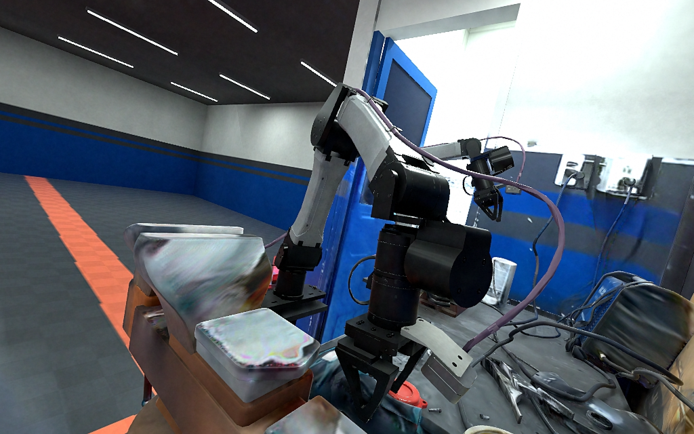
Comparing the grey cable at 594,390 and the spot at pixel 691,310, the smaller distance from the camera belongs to the grey cable at 594,390.
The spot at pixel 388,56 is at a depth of 1619 mm.
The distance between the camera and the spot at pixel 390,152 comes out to 327 mm.
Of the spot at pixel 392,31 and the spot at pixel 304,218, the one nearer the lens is the spot at pixel 304,218.
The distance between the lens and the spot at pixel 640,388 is 731 mm.
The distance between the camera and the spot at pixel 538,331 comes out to 870 mm.
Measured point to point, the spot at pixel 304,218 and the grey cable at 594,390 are 628 mm apart.
